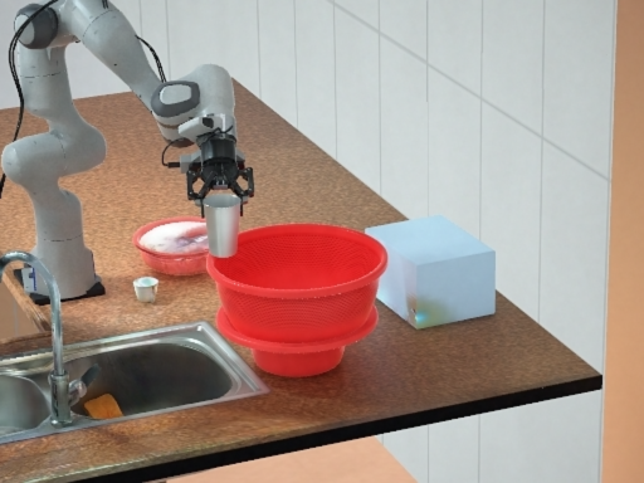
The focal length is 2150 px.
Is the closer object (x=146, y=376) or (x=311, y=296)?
(x=311, y=296)

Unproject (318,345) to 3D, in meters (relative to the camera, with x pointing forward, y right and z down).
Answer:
(4.517, -0.007, 0.218)

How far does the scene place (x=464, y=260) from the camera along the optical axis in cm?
483.4

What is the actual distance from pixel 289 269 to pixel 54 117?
0.648m

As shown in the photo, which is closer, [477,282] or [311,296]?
[311,296]

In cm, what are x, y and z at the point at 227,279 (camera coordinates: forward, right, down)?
(450.4, -19.9, 8.1)

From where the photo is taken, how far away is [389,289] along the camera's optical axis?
16.213 ft

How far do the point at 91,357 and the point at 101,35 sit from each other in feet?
2.357

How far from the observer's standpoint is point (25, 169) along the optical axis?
15.999 ft

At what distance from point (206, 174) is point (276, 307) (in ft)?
1.062

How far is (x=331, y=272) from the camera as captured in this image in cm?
479.2

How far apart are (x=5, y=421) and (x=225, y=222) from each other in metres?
0.717

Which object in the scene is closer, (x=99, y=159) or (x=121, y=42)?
(x=121, y=42)

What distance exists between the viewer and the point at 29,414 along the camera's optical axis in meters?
4.716

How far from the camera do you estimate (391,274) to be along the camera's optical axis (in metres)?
4.914

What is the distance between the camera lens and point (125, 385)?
190.95 inches

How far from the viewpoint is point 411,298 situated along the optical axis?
483.8 cm
